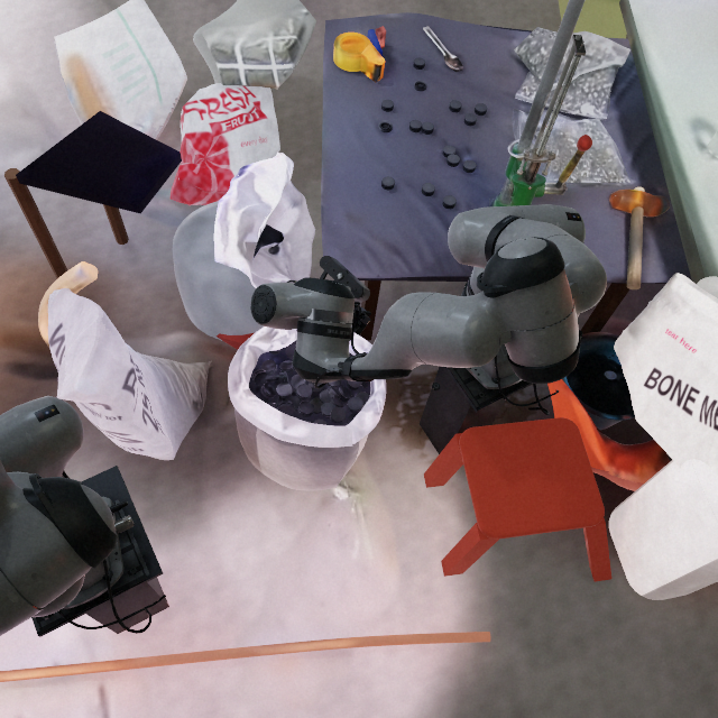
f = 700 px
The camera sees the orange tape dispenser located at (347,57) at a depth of 6.5 ft.
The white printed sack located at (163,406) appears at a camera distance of 5.7 ft.
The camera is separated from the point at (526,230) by 3.8 ft.
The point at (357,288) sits 4.4 ft from the camera.
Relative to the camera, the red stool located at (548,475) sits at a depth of 5.4 ft.
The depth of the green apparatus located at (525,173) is 5.2 ft.
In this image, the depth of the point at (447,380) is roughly 5.7 ft.
